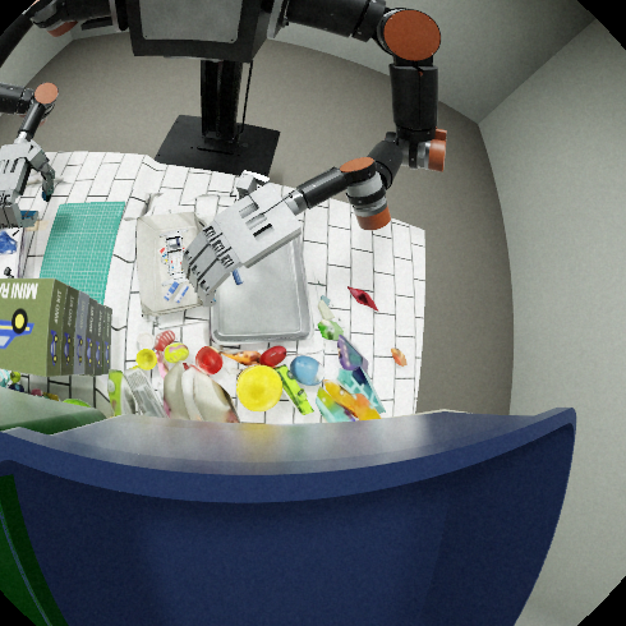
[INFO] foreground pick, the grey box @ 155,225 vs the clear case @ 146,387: the clear case
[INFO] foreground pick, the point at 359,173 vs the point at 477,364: the point at 359,173
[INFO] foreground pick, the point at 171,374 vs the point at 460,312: the point at 171,374
